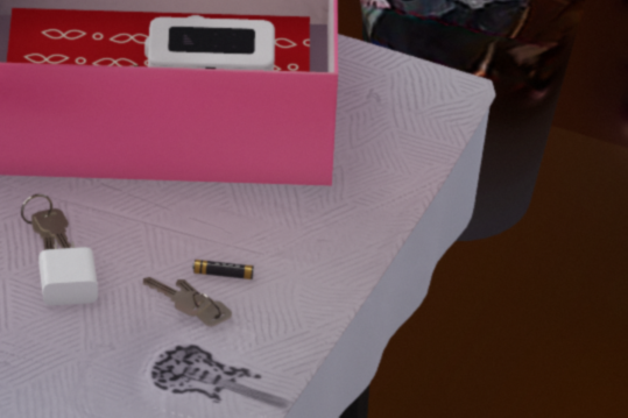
Does the white charger plug have a width larger than 0.07ft?
=> Yes
How far does the white charger plug lie from the point of view of this shot (feet)? Digits only.
=> 8.1
